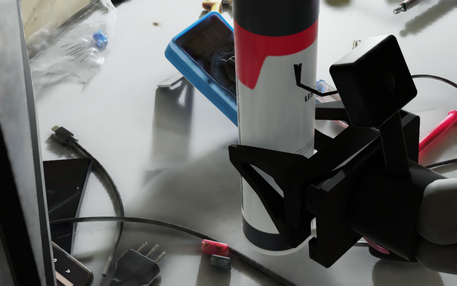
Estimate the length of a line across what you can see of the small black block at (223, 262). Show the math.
Actual size ≈ 1.7 cm
Endpoints: (211, 260), (231, 264)
Apparent size = √((231 - 211)² + (264 - 260)²) = 20 px
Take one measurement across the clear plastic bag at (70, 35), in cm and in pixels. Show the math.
Actual size ≈ 7.2 cm
Endpoints: (43, 25), (109, 50)
Apparent size = √((109 - 43)² + (50 - 25)²) = 71 px
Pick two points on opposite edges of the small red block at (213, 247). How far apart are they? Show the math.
Actual size ≈ 2.3 cm
Endpoints: (201, 245), (228, 251)
Apparent size = √((228 - 201)² + (251 - 245)²) = 28 px
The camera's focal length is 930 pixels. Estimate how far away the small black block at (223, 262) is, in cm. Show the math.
Depth = focal length · actual size / apparent size = 930 · 1.7 / 20 = 79.0 cm
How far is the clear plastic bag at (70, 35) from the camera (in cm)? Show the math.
Depth = focal length · actual size / apparent size = 930 · 7.2 / 71 = 94.3 cm
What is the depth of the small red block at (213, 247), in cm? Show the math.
Depth = focal length · actual size / apparent size = 930 · 2.3 / 28 = 76.4 cm
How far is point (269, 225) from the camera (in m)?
0.667
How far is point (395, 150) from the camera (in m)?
0.555
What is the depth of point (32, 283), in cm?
37.1
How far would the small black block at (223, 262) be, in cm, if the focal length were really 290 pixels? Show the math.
Depth = focal length · actual size / apparent size = 290 · 1.7 / 20 = 24.6 cm
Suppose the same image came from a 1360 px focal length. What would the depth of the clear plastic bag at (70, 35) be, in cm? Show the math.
Depth = focal length · actual size / apparent size = 1360 · 7.2 / 71 = 137.9 cm
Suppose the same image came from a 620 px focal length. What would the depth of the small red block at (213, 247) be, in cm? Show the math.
Depth = focal length · actual size / apparent size = 620 · 2.3 / 28 = 50.9 cm
